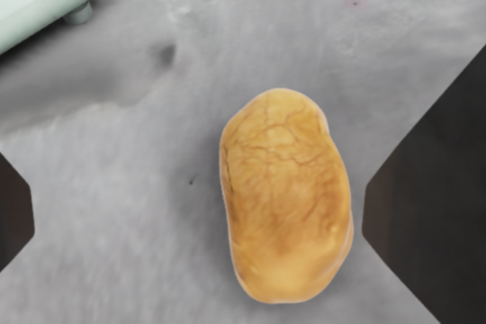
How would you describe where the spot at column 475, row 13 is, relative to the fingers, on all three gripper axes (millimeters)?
The three-part move needed to put the fingertips on the spot at column 475, row 13 is 162mm right, 52mm up and 187mm forward.
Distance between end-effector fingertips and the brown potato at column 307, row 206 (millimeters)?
From the end effector fingertips to the brown potato at column 307, row 206 it is 69mm.
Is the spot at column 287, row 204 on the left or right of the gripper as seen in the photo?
In the photo, the spot at column 287, row 204 is found to the right of the gripper.
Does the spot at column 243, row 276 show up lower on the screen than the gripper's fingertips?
Yes.
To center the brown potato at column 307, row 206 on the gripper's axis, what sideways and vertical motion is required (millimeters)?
Aligning the claw with the brown potato at column 307, row 206 in the gripper's own frame takes 37mm right and 20mm down.
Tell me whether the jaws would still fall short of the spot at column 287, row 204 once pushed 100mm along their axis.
no
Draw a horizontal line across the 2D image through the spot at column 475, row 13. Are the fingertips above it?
No.
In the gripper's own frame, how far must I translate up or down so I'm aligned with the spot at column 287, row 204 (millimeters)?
The up/down offset of the spot at column 287, row 204 from the tool axis, in the tool frame, is 20mm down.
